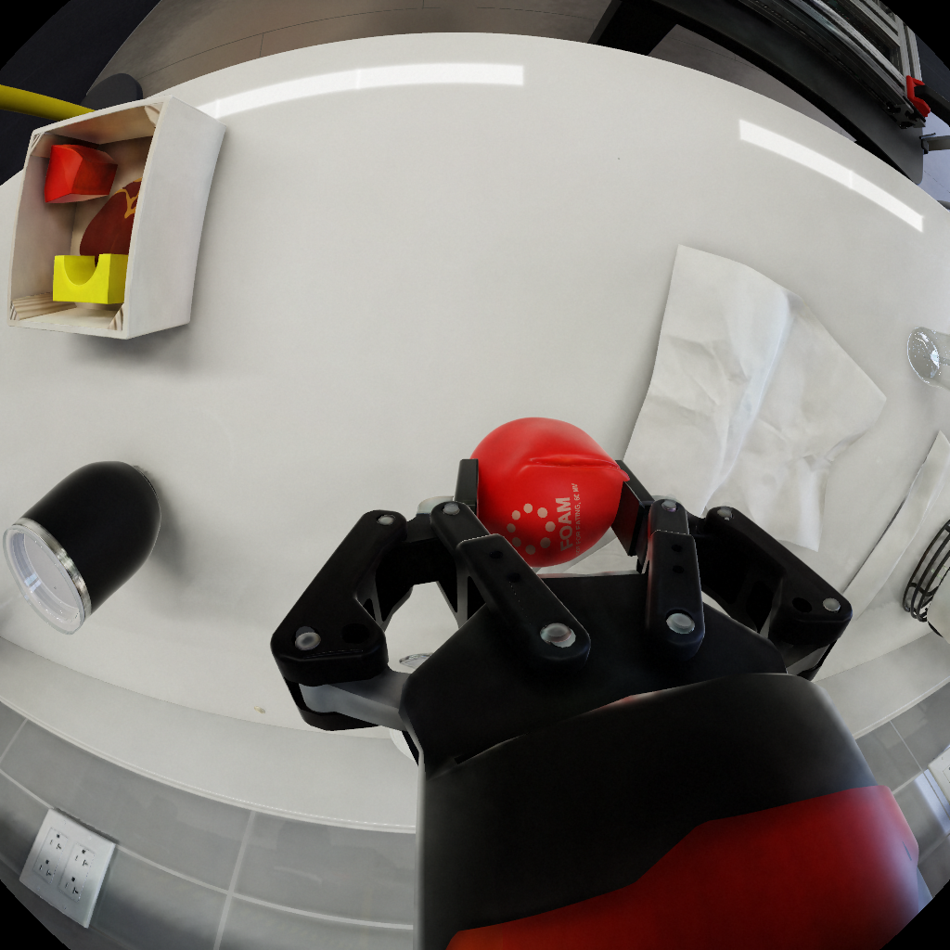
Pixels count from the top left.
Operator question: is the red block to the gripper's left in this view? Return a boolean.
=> True
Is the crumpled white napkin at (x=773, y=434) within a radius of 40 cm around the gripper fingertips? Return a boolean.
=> True
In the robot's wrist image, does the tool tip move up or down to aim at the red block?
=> Up.
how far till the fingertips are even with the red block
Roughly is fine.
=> 7 cm.
